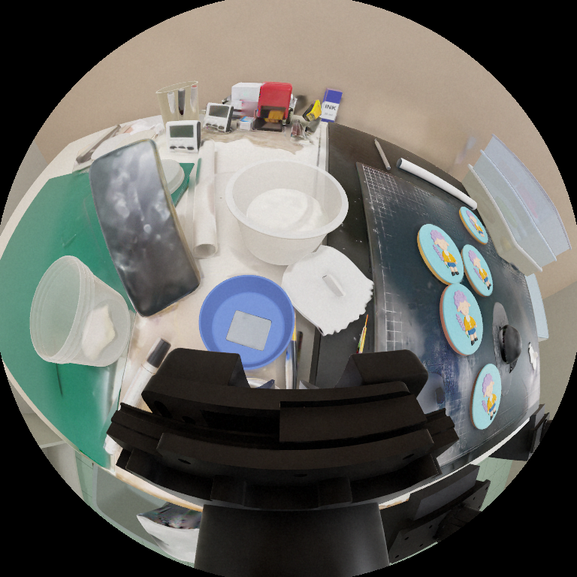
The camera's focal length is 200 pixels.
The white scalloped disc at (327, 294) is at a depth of 18.3 centimeters.
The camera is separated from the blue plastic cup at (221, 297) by 18.1 centimeters.
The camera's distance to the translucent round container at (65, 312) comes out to 12.2 centimeters.
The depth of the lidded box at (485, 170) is 28.8 centimeters.
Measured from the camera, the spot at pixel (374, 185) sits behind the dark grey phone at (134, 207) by 13.2 centimeters.
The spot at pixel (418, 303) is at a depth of 19.9 centimeters.
